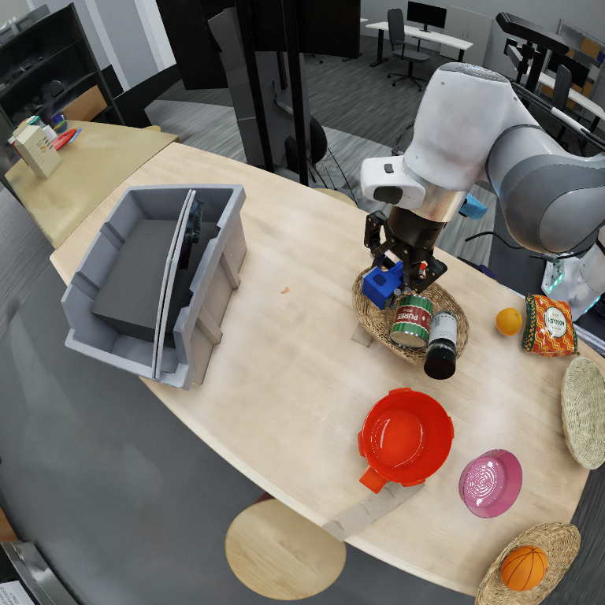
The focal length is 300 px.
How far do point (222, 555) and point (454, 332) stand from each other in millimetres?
1525

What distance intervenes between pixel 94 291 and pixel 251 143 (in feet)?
5.122

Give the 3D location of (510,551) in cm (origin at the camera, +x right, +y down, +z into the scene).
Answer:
(37.4, 44.6, 30.3)

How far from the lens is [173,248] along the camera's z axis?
0.301 meters

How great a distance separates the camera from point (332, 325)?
54.2 cm

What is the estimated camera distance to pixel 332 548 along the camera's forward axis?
59.1 centimetres

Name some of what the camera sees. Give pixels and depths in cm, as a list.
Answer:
- orange red noodle packet (553, 322): 46.1 cm
- pink bowl (486, 499): 36.6 cm
- red bowl (393, 436): 43.8 cm
- flat rectangular panel (188, 226): 35.2 cm
- pale yellow basket (577, 398): 41.2 cm
- grey plastic bin (91, 339): 47.8 cm

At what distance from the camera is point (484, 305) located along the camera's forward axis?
537 millimetres

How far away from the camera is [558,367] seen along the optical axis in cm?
45.7

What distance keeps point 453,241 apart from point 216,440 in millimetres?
1947

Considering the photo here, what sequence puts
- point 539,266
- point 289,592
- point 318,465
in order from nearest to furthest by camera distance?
point 318,465 < point 289,592 < point 539,266

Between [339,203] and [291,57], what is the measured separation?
3.039ft

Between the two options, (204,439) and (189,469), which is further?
(189,469)

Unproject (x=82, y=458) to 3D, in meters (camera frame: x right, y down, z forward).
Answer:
(-1.367, 0.966, 1.310)

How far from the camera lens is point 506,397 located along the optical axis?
17.64 inches

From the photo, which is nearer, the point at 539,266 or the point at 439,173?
the point at 439,173

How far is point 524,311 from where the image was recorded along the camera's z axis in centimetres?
52.3

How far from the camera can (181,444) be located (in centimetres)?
136.4
